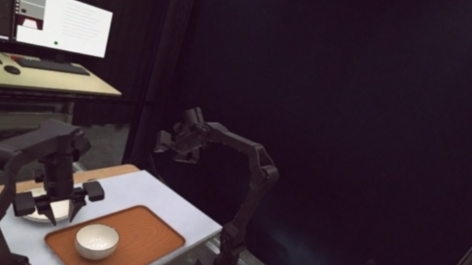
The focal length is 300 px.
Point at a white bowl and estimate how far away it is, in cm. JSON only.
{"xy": [103, 245], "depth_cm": 92.2}
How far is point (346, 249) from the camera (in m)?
1.834
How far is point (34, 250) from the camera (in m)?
0.835
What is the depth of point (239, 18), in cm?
196.8
